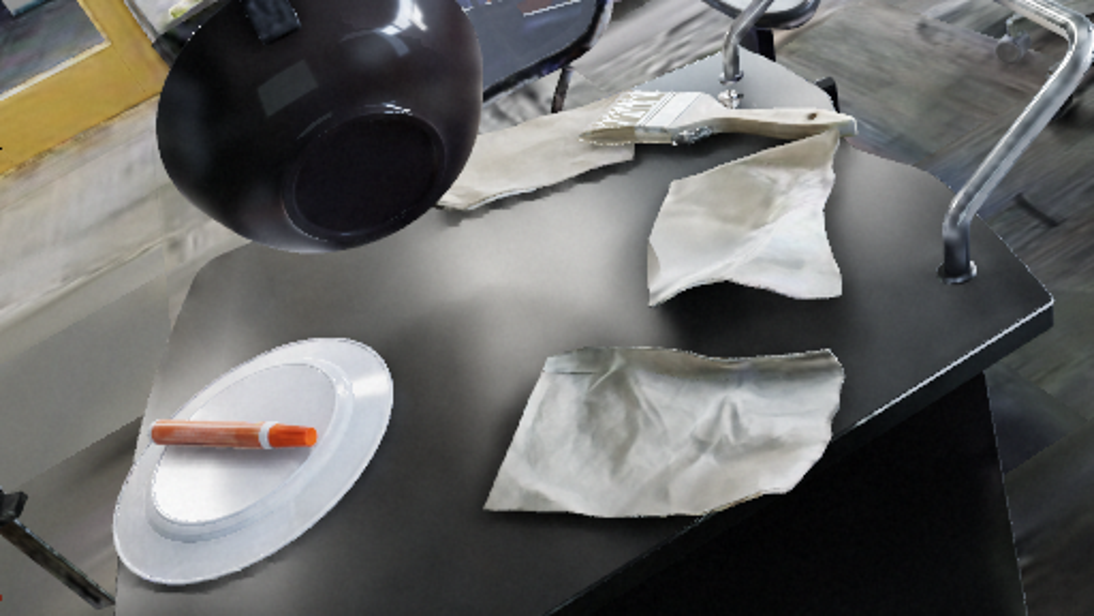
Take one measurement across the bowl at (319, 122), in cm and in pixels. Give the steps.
Physical size ≈ 18.1 cm
Edge pixels: (156, 126), (480, 126)
Size in pixels = 480 - 156 = 324 px
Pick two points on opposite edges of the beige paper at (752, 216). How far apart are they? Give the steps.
Physical size ≈ 10.6 cm
Edge pixels: (654, 222), (822, 213)
Size in pixels = √((822 - 654)² + (222 - 213)²) = 168 px
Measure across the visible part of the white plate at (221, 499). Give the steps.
Physical size ≈ 18.8 cm
Edge pixels: (138, 575), (367, 346)
Size in pixels = √((367 - 138)² + (575 - 346)²) = 324 px
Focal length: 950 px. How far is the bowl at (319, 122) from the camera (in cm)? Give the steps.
Depth = focal length · physical size / size in pixels = 950 · 18.1 / 324 = 53.1 cm
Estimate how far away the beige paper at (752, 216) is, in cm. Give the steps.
Depth = focal length · physical size / size in pixels = 950 · 10.6 / 168 = 59.9 cm
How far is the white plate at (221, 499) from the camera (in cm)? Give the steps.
Depth = focal length · physical size / size in pixels = 950 · 18.8 / 324 = 55.1 cm
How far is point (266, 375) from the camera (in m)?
0.62
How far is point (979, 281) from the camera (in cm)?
47.1
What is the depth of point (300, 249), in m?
0.58
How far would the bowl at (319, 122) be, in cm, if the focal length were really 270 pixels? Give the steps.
Depth = focal length · physical size / size in pixels = 270 · 18.1 / 324 = 15.1 cm
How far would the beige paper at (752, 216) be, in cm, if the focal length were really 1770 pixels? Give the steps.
Depth = focal length · physical size / size in pixels = 1770 · 10.6 / 168 = 111.7 cm
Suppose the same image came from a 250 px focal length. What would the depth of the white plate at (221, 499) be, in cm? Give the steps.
Depth = focal length · physical size / size in pixels = 250 · 18.8 / 324 = 14.5 cm
